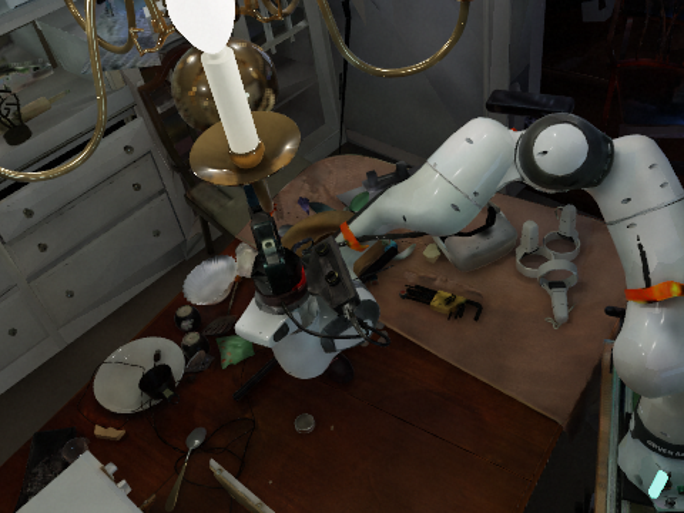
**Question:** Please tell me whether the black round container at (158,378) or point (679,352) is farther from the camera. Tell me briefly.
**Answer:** Farther: the black round container at (158,378)

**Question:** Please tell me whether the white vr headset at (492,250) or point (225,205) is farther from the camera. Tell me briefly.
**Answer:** Farther: point (225,205)

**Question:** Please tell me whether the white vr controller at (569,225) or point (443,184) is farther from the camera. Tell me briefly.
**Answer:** Farther: the white vr controller at (569,225)

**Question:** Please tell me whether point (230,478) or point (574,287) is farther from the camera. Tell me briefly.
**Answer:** Farther: point (574,287)

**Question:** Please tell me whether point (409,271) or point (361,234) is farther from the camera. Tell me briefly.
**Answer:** Farther: point (409,271)

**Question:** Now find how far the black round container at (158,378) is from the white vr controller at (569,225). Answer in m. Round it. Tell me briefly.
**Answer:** Roughly 1.1 m in a straight line.

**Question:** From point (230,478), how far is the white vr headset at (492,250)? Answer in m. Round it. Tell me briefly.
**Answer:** My estimate is 0.8 m.

